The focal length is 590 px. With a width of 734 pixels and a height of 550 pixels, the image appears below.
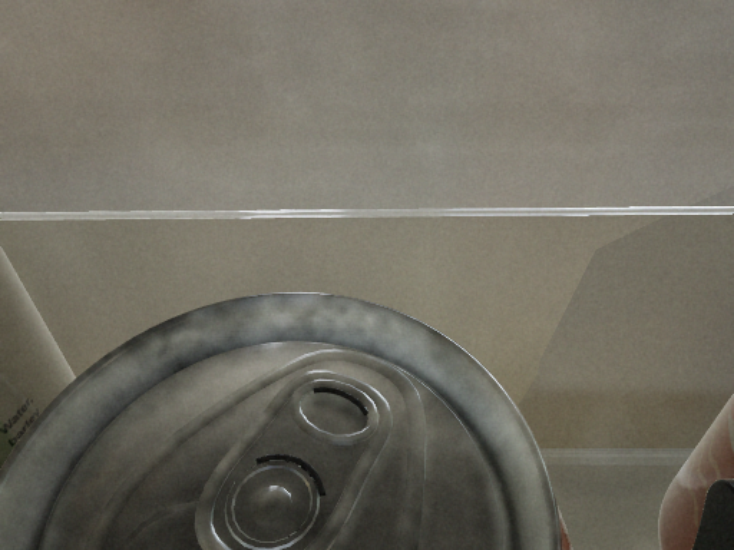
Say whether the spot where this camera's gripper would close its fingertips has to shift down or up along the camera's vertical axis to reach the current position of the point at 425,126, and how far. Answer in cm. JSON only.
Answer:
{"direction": "up", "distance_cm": 5.8}

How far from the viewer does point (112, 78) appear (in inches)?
4.74

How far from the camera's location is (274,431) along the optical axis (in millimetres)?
64

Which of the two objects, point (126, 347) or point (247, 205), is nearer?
point (126, 347)

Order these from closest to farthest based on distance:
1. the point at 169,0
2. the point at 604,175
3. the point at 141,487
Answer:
the point at 141,487
the point at 169,0
the point at 604,175

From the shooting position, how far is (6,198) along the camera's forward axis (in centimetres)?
14.1

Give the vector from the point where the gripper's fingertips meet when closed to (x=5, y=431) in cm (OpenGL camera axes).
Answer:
(-6.5, -0.4, -3.6)

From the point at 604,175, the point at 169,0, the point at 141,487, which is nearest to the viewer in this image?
the point at 141,487

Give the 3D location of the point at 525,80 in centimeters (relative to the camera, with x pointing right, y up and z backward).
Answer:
(3.2, 3.9, -12.0)

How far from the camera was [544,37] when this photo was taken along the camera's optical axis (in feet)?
0.374

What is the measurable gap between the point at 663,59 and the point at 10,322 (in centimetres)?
13.6

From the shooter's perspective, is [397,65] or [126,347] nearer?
[126,347]

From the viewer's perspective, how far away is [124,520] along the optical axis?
2.28 inches

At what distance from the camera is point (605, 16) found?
0.111 metres

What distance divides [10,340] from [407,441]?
0.086 metres

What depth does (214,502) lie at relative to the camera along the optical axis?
0.190 ft

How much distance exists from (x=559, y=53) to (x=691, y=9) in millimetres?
24

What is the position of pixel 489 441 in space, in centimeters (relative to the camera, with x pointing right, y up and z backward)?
(1.4, -1.9, -6.6)

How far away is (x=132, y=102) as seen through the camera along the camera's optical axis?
0.124 metres

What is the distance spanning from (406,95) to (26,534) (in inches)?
3.90

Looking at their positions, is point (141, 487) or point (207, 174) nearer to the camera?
point (141, 487)

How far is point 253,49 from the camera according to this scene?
0.116m

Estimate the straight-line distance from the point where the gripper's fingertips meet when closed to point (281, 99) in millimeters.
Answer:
79

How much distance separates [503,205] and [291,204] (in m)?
0.051

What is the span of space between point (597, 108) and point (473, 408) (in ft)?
0.273

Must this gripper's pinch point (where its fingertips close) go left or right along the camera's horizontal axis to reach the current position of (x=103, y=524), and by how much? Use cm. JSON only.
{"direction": "left", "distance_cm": 2.2}

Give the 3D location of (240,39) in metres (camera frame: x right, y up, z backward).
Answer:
(-0.025, 0.046, -0.115)
